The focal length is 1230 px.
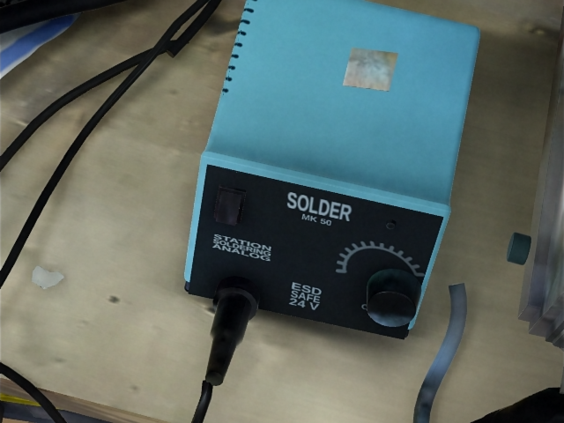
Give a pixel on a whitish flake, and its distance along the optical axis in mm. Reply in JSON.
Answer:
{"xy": [55, 278], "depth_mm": 606}

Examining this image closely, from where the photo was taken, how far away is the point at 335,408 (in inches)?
23.27

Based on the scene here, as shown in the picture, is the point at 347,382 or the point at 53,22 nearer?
the point at 347,382

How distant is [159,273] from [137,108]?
0.091m

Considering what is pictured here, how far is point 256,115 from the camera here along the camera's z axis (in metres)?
0.552

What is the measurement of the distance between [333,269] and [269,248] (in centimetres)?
3.1

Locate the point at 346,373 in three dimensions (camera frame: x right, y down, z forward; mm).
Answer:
(31, 79, 597)

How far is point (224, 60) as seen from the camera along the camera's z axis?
25.79 inches

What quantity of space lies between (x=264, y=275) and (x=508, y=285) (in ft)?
0.431

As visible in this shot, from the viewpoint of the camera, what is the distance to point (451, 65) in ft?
1.859

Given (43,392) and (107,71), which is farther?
(107,71)

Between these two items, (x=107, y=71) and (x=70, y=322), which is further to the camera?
(x=107, y=71)

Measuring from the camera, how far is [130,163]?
0.632 m

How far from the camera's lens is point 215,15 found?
2.180ft

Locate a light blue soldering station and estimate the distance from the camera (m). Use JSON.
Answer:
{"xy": [306, 190], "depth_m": 0.531}

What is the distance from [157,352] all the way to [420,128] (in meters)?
0.168

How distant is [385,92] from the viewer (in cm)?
56.0

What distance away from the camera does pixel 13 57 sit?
0.637 metres

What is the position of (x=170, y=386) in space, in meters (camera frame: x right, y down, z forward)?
(-0.054, 0.084, 0.592)
